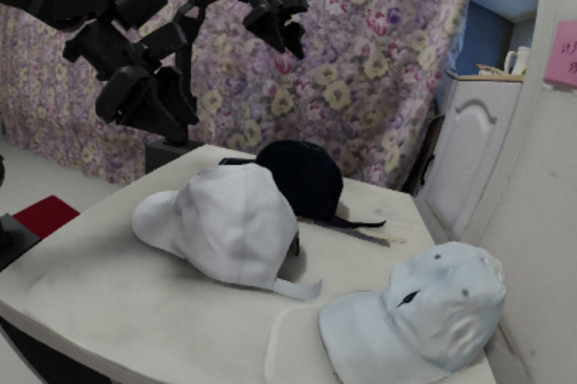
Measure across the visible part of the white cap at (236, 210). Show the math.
Physical size: about 15.6 cm
Endpoints: (220, 280), (247, 163)
Size in pixels = sqrt((247 - 220)^2 + (280 - 163)^2) = 120 px
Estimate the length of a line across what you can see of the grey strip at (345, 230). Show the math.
Physical size: about 15.6 cm
Endpoints: (313, 220), (390, 244)
Size in pixels = sqrt((390 - 313)^2 + (244 - 220)^2) = 81 px
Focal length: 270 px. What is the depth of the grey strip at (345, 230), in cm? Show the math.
Depth = focal length * physical size / size in pixels = 270 * 15.6 / 81 = 52.0 cm
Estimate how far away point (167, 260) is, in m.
0.337
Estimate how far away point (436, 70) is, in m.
0.788
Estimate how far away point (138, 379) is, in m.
0.192
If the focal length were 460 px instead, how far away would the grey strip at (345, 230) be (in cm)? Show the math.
Depth = focal length * physical size / size in pixels = 460 * 15.6 / 81 = 88.6 cm
